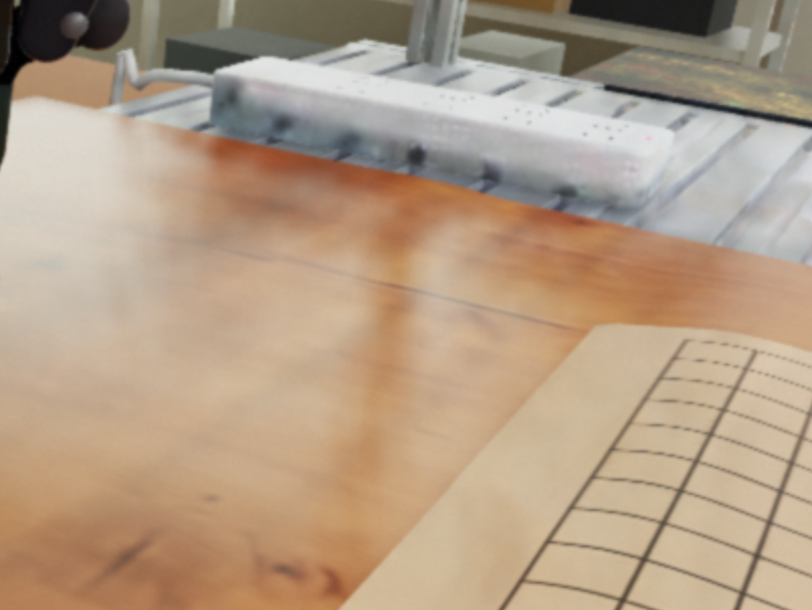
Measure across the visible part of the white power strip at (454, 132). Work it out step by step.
Actual size: about 23.9 cm
Opposite edges: (212, 87), (664, 172)
Apparent size = sqrt((664 - 212)^2 + (172 - 87)^2) = 460 px
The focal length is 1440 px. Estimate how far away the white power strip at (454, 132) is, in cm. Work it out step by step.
Distance = focal length * actual size / apparent size = 1440 * 23.9 / 460 = 74.8 cm
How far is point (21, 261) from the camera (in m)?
0.537
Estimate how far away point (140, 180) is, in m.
0.659
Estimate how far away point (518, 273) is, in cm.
58.8
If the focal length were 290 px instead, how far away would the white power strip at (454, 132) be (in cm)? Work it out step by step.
Distance = focal length * actual size / apparent size = 290 * 23.9 / 460 = 15.1 cm
